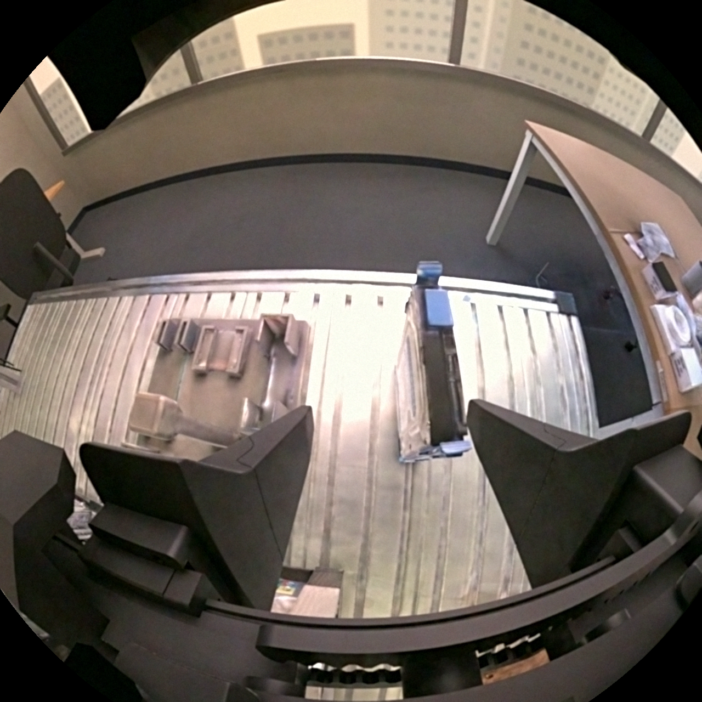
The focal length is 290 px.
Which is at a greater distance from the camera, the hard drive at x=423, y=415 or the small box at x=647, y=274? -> small box
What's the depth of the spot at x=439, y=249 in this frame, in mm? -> 1455
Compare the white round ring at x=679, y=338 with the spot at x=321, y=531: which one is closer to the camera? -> spot at x=321, y=531
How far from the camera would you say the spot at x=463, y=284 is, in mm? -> 366
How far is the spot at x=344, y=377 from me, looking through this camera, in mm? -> 322
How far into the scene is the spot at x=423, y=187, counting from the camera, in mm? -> 1692
